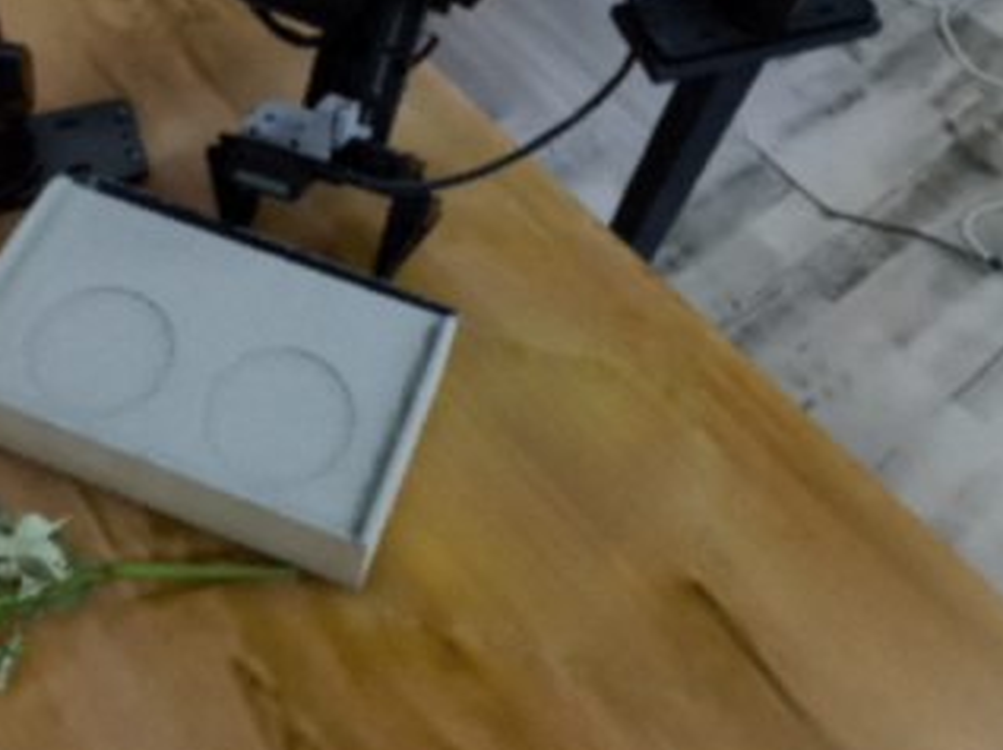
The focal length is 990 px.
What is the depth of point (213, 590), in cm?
53.7
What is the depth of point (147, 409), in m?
0.509
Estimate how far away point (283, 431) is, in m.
0.511
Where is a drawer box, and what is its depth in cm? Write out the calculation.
Position in the image: (204, 393)
Opposite edges: (130, 499), (236, 224)
Apparent span = √((236 - 130)² + (499 - 224)²) = 295 px
True span ≈ 16.9 cm
Depth = focal length · true span / apparent span = 990 · 16.9 / 295 = 56.7 cm
